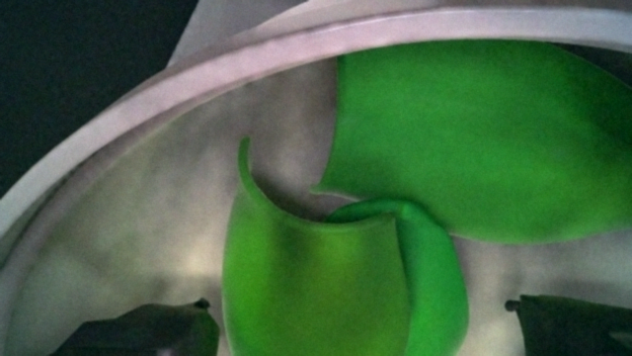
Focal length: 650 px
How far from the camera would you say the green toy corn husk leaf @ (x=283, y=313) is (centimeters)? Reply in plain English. Looking through the camera, the green toy corn husk leaf @ (x=283, y=313) is about 9.5 centimeters away.
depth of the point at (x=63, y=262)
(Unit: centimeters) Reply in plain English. The camera is separated from the point at (x=63, y=262) by 8.0 centimeters.
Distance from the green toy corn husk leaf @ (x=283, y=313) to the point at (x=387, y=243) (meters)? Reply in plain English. The actual distance between the point at (x=387, y=243) and the green toy corn husk leaf @ (x=283, y=313) is close to 0.019 meters.
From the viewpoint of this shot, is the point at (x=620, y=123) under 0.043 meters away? no
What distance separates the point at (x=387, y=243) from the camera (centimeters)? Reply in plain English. From the viewpoint of this photo, the point at (x=387, y=243) is 8.8 centimeters away.
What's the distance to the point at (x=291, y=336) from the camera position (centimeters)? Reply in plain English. The point at (x=291, y=336) lies at roughly 9.6 centimeters from the camera.
